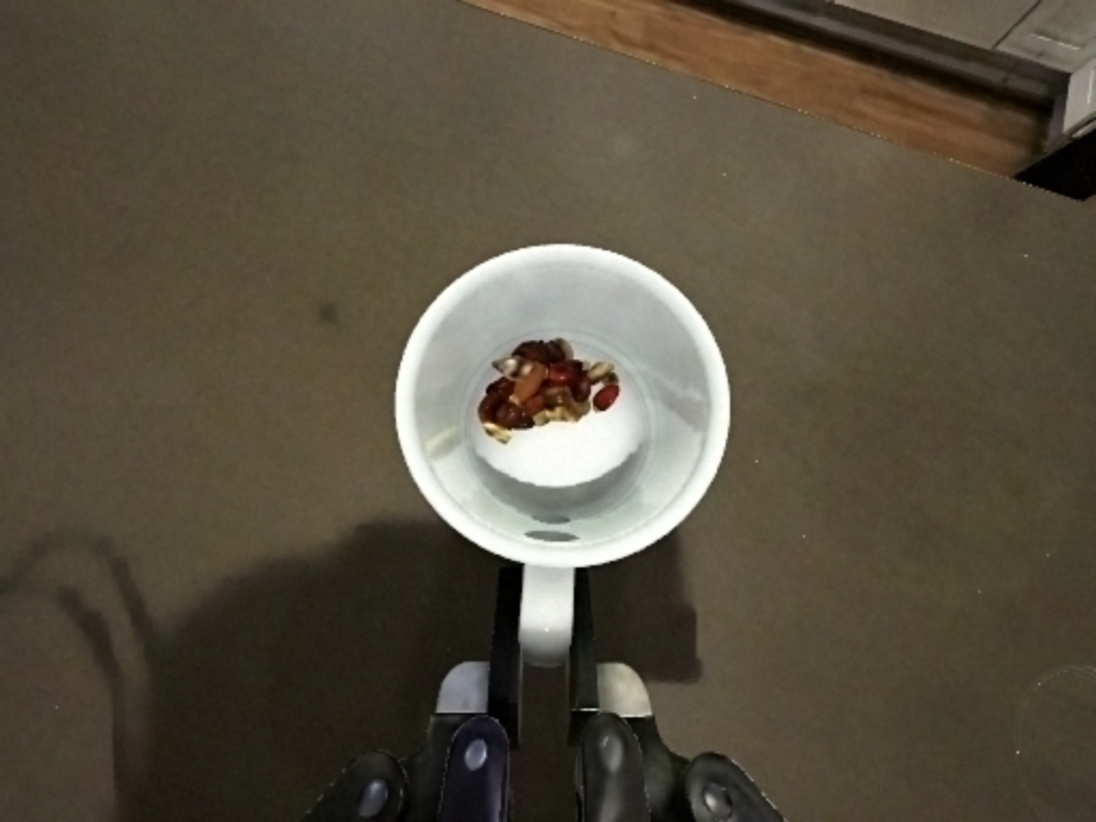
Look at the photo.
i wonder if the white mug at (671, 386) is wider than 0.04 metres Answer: Yes
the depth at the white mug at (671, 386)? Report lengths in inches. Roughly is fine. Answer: 5 inches
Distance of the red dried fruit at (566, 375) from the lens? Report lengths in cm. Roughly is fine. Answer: 16 centimetres
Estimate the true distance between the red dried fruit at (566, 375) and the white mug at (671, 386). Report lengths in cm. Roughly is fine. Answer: 5 centimetres
